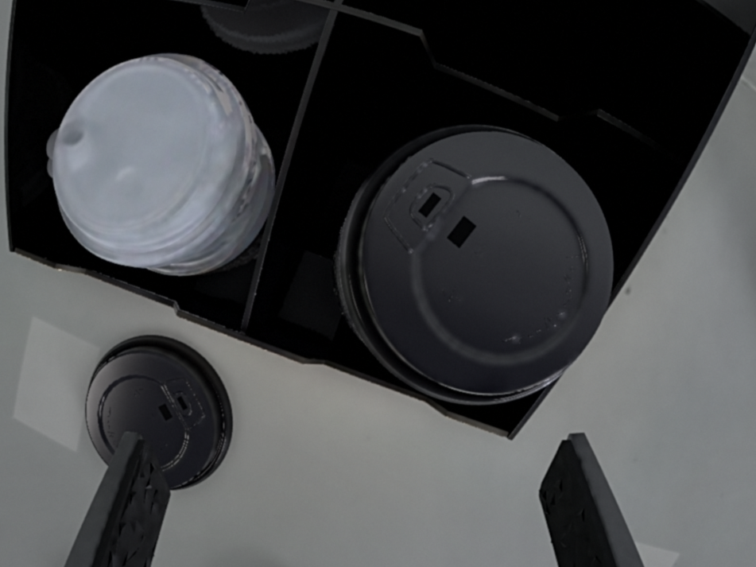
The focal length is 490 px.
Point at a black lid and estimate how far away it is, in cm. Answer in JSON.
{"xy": [491, 281], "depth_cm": 13.6}
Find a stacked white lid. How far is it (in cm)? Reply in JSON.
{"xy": [119, 145], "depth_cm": 16.1}
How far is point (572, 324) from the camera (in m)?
0.137
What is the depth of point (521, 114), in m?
0.160
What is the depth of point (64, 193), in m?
0.163
